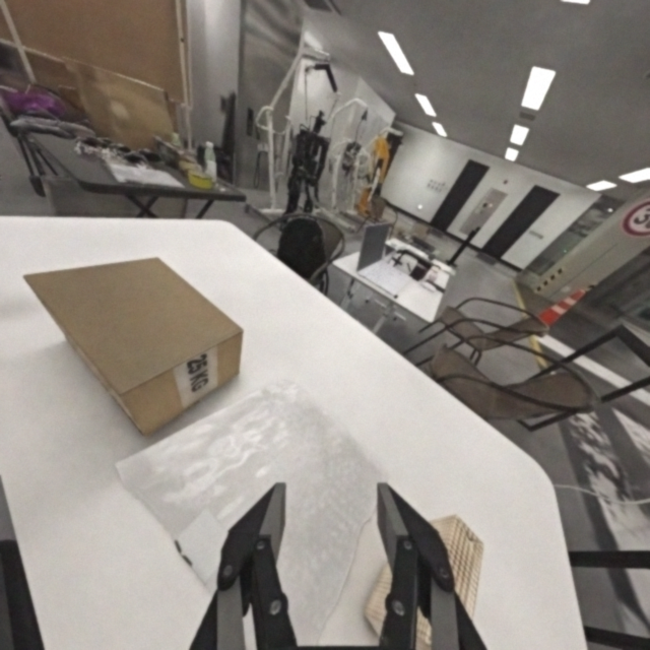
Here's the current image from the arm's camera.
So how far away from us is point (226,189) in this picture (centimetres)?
~127.9 cm
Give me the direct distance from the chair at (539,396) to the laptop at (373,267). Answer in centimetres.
~107.8 cm
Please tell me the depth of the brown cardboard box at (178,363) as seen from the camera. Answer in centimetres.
~22.8 cm
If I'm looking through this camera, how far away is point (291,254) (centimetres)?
~134.0 cm
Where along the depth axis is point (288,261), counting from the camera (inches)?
~54.0 in
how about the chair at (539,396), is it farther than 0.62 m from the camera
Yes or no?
yes
